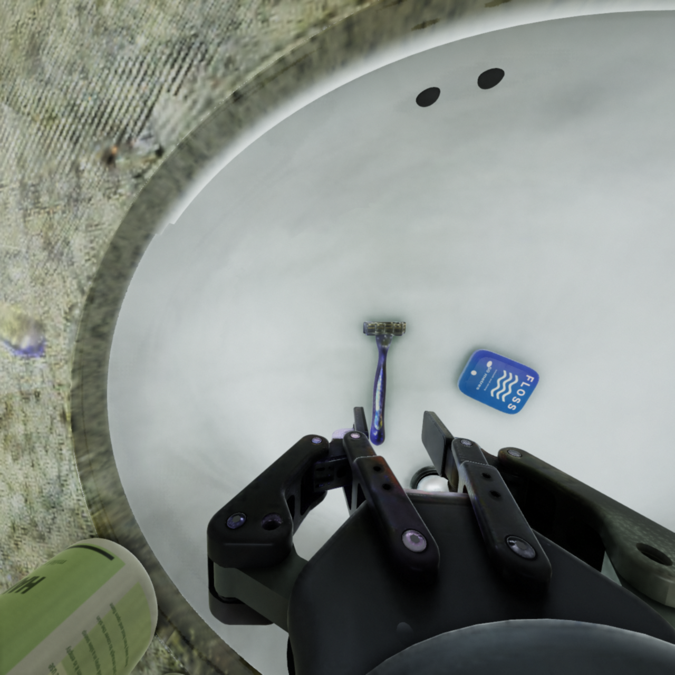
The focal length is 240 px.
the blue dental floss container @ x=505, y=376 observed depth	20.1 cm
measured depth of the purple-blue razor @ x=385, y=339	21.9 cm
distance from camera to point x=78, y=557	11.6 cm
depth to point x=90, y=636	9.9 cm
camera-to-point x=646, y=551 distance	6.6 cm
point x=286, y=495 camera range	8.5 cm
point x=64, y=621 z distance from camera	9.7 cm
